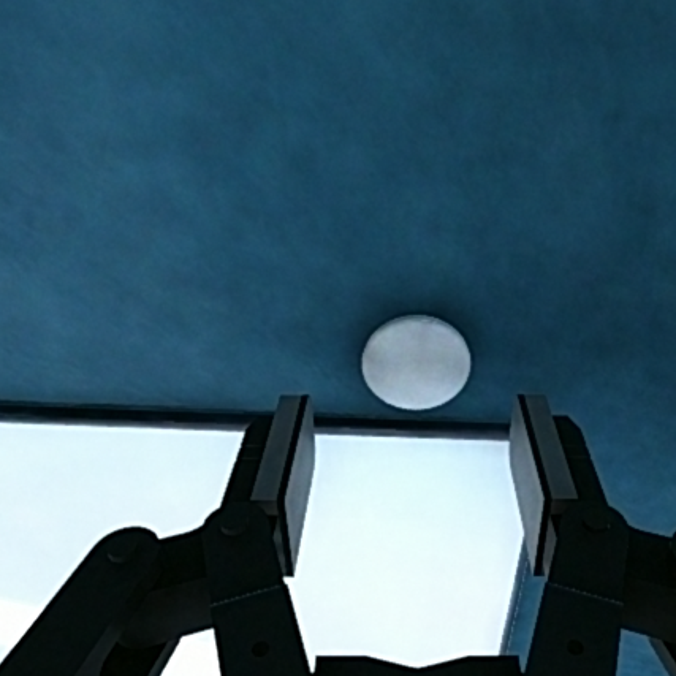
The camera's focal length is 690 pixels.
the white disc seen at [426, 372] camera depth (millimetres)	181
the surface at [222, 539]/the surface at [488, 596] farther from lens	surface at [488, 596]
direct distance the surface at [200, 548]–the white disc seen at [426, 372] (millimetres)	76
